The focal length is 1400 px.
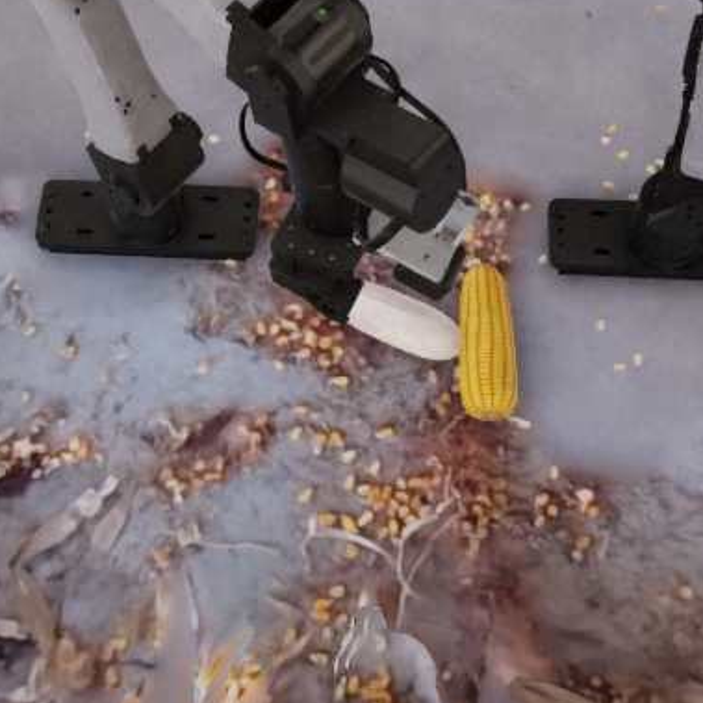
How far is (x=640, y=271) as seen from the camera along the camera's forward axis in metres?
1.250

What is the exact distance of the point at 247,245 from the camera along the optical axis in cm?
124.7

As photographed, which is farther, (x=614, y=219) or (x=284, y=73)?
(x=614, y=219)

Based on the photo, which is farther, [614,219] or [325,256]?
[614,219]

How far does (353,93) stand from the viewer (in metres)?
0.894

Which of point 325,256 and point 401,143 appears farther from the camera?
point 325,256

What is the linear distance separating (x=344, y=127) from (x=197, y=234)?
1.301 ft

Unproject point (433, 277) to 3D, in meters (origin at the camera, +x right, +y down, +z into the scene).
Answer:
(0.056, -0.051, 0.970)

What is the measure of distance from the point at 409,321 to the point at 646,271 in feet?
0.735

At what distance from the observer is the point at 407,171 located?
0.864 metres

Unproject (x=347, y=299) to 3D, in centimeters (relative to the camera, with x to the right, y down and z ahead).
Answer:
(-0.3, -3.7, 99.6)

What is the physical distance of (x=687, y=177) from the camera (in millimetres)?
1123

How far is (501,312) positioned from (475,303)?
0.023m

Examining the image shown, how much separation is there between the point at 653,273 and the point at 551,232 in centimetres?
9.6

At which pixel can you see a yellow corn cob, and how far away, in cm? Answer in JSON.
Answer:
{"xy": [486, 305], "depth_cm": 119.9}

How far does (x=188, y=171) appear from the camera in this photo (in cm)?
115.6

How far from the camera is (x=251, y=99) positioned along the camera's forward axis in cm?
87.9

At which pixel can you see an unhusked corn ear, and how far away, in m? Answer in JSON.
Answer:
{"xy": [416, 325], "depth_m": 1.190}

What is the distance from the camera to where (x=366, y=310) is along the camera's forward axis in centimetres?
119.8
